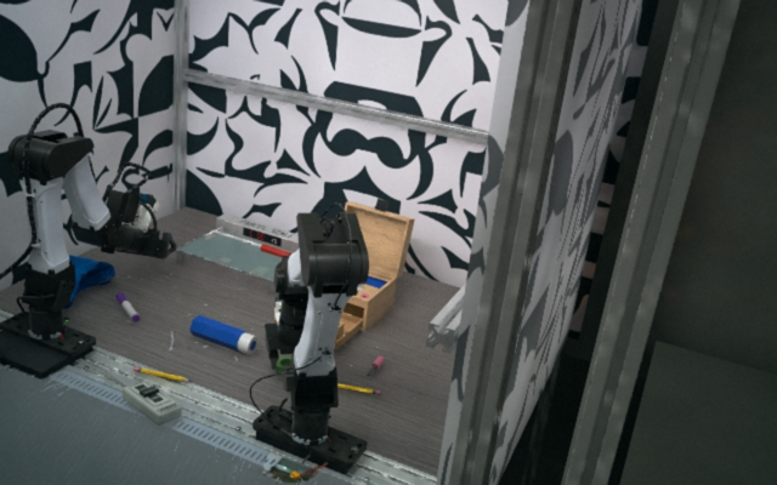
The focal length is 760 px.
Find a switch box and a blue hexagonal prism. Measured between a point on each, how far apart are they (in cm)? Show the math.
Switch box: at (137, 393), depth ≈ 137.9 cm
Blue hexagonal prism: at (205, 324), depth ≈ 161.1 cm
Offset across the image ≈ 12.1 cm
Depth offset = 161.1 - 137.9 = 23.2 cm
Total distance = √(offset across the image² + depth offset²) = √(12.1² + 23.2²) = 26.2 cm
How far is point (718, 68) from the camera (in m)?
0.60
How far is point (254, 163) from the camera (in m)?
2.18
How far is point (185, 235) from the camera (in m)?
2.10
